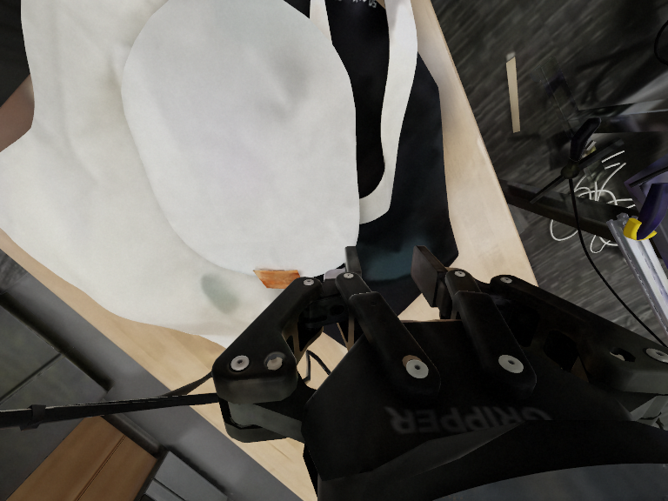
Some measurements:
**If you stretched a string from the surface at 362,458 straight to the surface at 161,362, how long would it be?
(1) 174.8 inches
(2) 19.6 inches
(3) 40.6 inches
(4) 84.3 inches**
2

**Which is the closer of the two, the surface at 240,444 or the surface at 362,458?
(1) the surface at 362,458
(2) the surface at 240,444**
1

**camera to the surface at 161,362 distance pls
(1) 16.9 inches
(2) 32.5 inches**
1

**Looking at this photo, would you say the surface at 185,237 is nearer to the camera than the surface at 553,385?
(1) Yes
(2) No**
2

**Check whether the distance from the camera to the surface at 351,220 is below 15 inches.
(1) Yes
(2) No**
1

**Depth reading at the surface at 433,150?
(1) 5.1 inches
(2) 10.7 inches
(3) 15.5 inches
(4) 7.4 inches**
2

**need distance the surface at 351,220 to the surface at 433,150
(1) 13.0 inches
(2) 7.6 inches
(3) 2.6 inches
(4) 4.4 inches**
4

